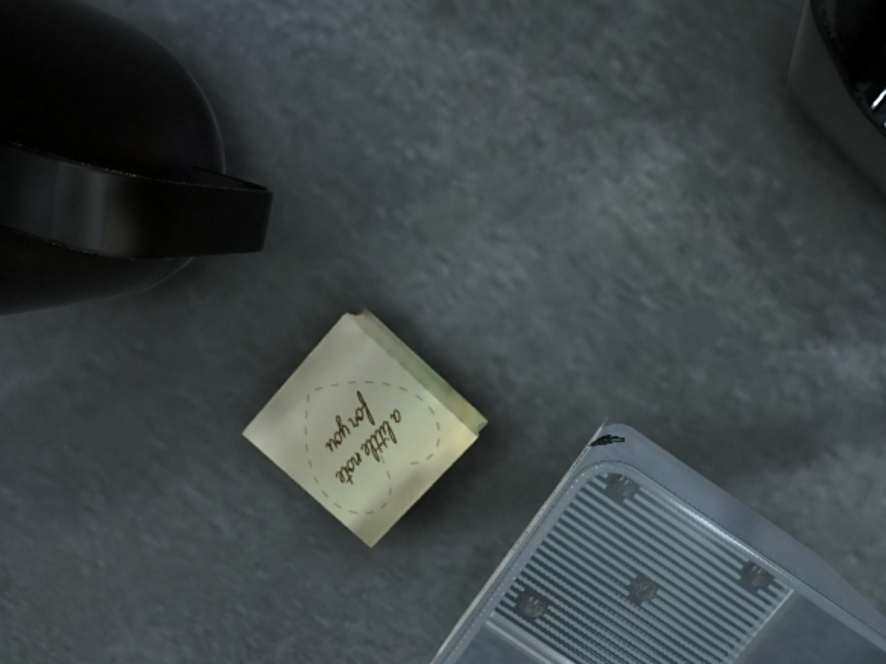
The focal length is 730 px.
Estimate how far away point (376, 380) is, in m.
0.205
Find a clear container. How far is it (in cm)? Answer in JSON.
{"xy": [702, 637], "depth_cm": 23.2}
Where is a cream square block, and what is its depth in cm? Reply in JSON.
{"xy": [383, 445], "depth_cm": 20.9}
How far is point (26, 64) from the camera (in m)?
0.137
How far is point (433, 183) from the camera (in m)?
0.213
